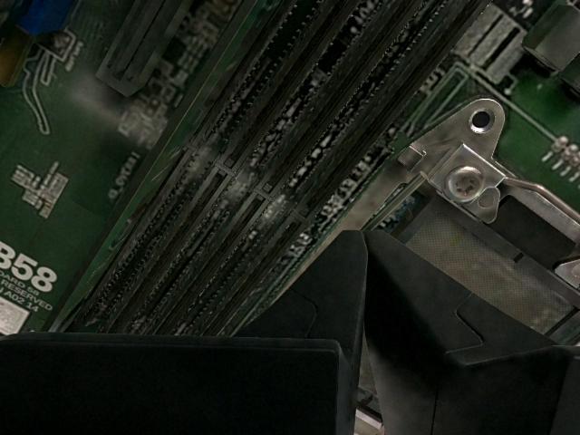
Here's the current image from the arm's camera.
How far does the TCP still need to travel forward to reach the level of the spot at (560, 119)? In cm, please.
It's 2 centimeters.
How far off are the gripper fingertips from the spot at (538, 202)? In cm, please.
Looks like 5 centimeters.
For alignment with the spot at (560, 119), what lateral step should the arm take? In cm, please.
4 centimeters right.
